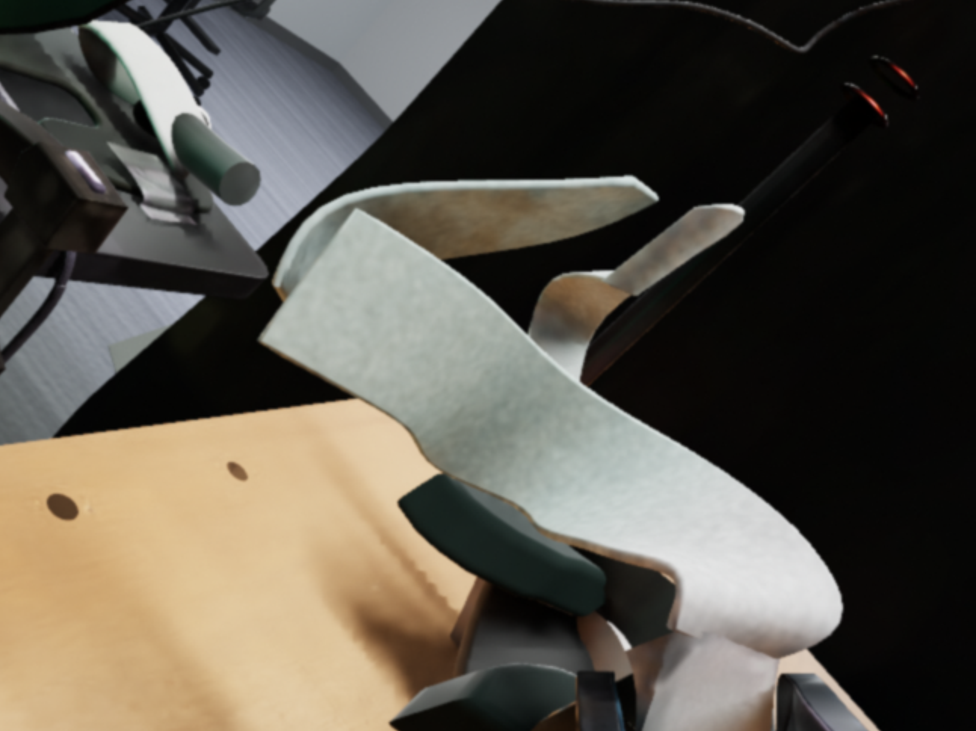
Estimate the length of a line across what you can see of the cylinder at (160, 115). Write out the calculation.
True span: about 3.6 cm
Endpoints: (143, 129), (190, 91)
Span in the image = sqrt((190 - 143)^2 + (129 - 91)^2) = 60 px
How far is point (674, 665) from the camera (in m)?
0.147
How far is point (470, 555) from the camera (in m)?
0.285
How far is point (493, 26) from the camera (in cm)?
84.8
